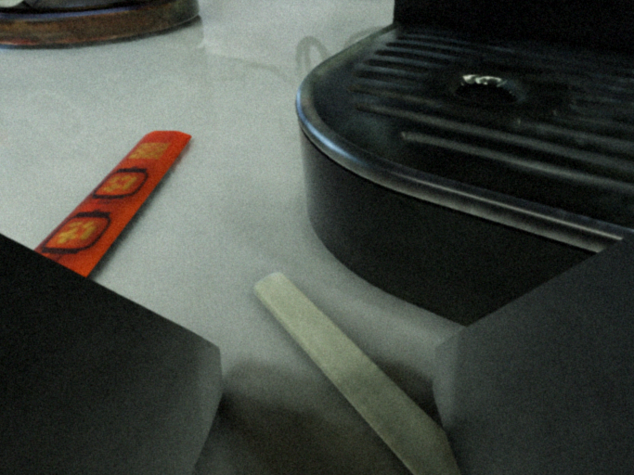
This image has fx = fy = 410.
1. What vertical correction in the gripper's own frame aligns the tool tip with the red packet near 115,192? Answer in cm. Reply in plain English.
For the arm to point straight at the red packet near 115,192, its up/down shift in the gripper frame is 2.4 cm up.
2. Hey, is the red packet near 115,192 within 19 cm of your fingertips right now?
Yep.
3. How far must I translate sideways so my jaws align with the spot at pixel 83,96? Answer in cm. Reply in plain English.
The left-right offset of the spot at pixel 83,96 with respect to the end effector is 13.8 cm to the left.
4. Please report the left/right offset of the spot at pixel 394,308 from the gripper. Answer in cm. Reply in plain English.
Compared with the fingertips, the spot at pixel 394,308 sits off to the side by 1.8 cm to the right.
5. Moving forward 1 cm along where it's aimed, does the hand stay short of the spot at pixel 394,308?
Yep.
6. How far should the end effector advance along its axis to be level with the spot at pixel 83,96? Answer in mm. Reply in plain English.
In the pointing direction, the distance still to close between the jaws and the spot at pixel 83,96 is 159 mm.
